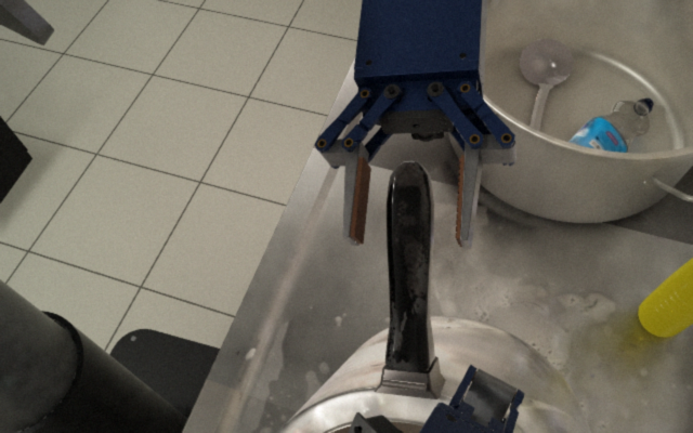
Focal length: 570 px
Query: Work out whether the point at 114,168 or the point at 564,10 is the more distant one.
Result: The point at 114,168 lies farther out.
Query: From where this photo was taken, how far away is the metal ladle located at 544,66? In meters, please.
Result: It's 0.99 metres away.
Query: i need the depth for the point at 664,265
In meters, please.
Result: 0.80 metres from the camera.
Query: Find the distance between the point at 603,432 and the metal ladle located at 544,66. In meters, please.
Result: roughly 0.61 metres
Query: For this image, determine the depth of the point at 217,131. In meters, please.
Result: The camera is 2.13 metres from the point at 217,131.
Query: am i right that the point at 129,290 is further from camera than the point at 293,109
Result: No.
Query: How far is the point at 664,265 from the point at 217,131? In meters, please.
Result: The distance is about 1.68 metres.
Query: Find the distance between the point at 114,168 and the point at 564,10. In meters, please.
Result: roughly 1.64 metres
